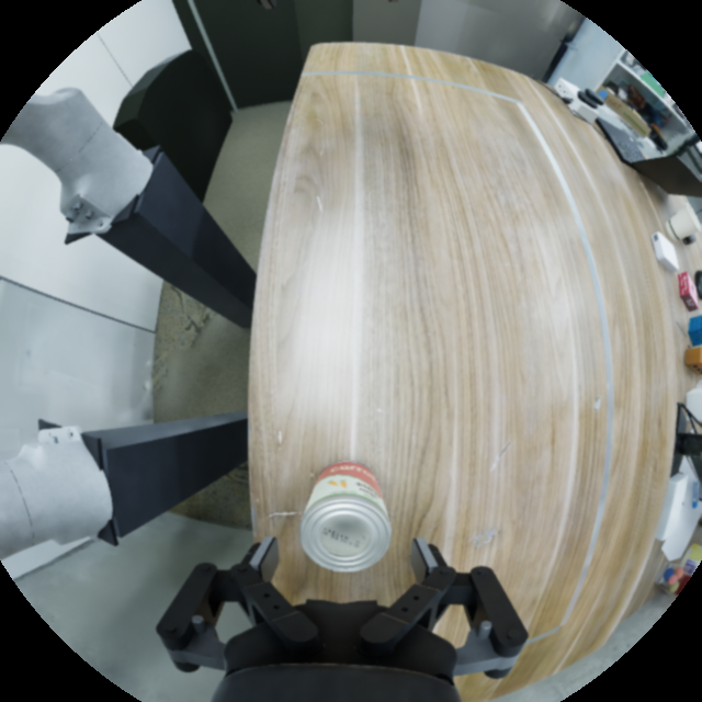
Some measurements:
Input: What's the z-distance of the soup can at <344, 489> from the camera, in cm? Answer in JSON.
Output: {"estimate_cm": 18.3}
Input: What's the z-distance of the spot at <321, 329> from the camera, in cm? Answer in JSON.
Output: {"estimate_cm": 28.7}
Input: Depth estimate for the spot at <404, 251>, please. Give it in cm. Answer in JSON.
Output: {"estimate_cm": 29.9}
Input: Estimate the distance from the camera to the spot at <524, 355>. Give it in cm. Answer in JSON.
Output: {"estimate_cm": 28.3}
Input: Guess how far the spot at <510, 293> is from the lens. Give it in cm. Answer in JSON.
Output: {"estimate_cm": 29.3}
Input: How far is the spot at <462, 486> from me, looking through this camera, in cm? Answer in JSON.
Output: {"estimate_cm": 26.3}
Input: Say whether the spot at <521, 471> is located less than 20 cm from the camera that shot this. Answer in JSON.
Output: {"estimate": false}
